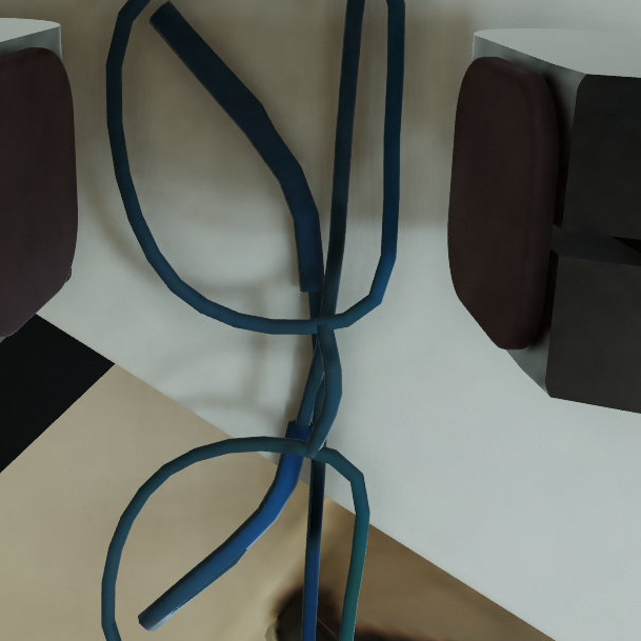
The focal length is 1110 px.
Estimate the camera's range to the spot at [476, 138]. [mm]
The camera is 129 millimetres from the spot at [476, 138].

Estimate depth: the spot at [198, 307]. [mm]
The spot at [198, 307] sits about 162 millimetres away.

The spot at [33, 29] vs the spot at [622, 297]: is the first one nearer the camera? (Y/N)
N

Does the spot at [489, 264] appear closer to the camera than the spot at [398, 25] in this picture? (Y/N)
Y

